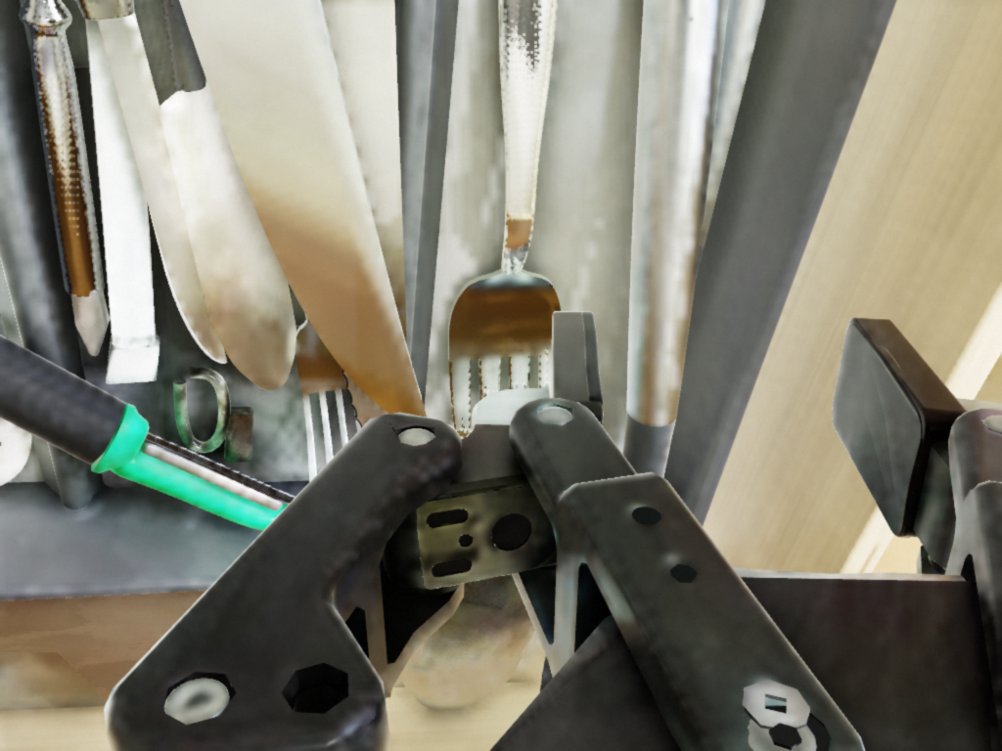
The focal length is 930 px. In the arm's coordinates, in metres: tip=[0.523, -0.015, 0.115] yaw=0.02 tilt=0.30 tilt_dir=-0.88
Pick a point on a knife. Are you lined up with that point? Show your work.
Knife: at (333, 246)
Going straight down, the gripper lands at: (566, 81)
Gap right in the image ≈ -0.071 m
Gap up in the image ≈ -0.029 m
Image right, in the arm's axes = (cos(yaw), sin(yaw)) = (cos(0.02), sin(0.02)) = (1.000, 0.020)
Image up, in the arm's axes = (-sin(yaw), cos(yaw)) = (-0.020, 1.000)
Move = gap right · image right + gap up · image up = -0.071 · (1.000, 0.020) + (-0.029) · (-0.020, 1.000) = (-0.070, -0.030) m
Goal = tip + move = (0.523, -0.015) + (-0.070, -0.030) = (0.453, -0.045) m
Length of the move = √((-0.070)² + (-0.030)²) = 0.076 m
Lined up (within 0.02 m)? 0.076 ≥ 0.02, so no
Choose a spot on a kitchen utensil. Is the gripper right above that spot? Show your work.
Kitchen utensil: at (666, 228)
Going straight down, the gripper lands at: (566, 81)
Gap right in the image ≈ 0.021 m
Gap up in the image ≈ -0.027 m
Image right, in the arm's axes = (cos(yaw), sin(yaw)) = (cos(0.02), sin(0.02)) = (1.000, 0.020)
Image up, in the arm's axes = (-sin(yaw), cos(yaw)) = (-0.020, 1.000)
Move = gap right · image right + gap up · image up = 0.021 · (1.000, 0.020) + (-0.027) · (-0.020, 1.000) = (0.022, -0.027) m
Goal = tip + move = (0.523, -0.015) + (0.022, -0.027) = (0.545, -0.042) m
Length of the move = √(0.022² + (-0.027)²) = 0.035 m
Lined up (within 0.02 m)? 0.035 ≥ 0.02, so no
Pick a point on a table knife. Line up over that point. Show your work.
Table knife: at (124, 71)
Going straight down, the gripper lands at: (566, 81)
Gap right in the image ≈ -0.119 m
Gap up in the image ≈ 0.014 m
Image right, in the arm's axes = (cos(yaw), sin(yaw)) = (cos(0.02), sin(0.02)) = (1.000, 0.020)
Image up, in the arm's axes = (-sin(yaw), cos(yaw)) = (-0.020, 1.000)
Move = gap right · image right + gap up · image up = -0.119 · (1.000, 0.020) + 0.014 · (-0.020, 1.000) = (-0.119, 0.012) m
Goal = tip + move = (0.523, -0.015) + (-0.119, 0.012) = (0.404, -0.003) m
Length of the move = √((-0.119)² + 0.012²) = 0.120 m
Lined up before moving (within 0.02 m)? 0.120 ≥ 0.02, so no
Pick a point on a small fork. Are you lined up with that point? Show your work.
Small fork: at (319, 359)
Going straight down, the gripper lands at: (566, 81)
Gap right in the image ≈ -0.082 m
Gap up in the image ≈ -0.087 m
Image right, in the arm's axes = (cos(yaw), sin(yaw)) = (cos(0.02), sin(0.02)) = (1.000, 0.020)
Image up, in the arm's axes = (-sin(yaw), cos(yaw)) = (-0.020, 1.000)
Move = gap right · image right + gap up · image up = -0.082 · (1.000, 0.020) + (-0.087) · (-0.020, 1.000) = (-0.080, -0.089) m
Goal = tip + move = (0.523, -0.015) + (-0.080, -0.089) = (0.443, -0.104) m
Length of the move = √((-0.080)² + (-0.089)²) = 0.120 m
Lined up (within 0.02 m)? 0.120 ≥ 0.02, so no
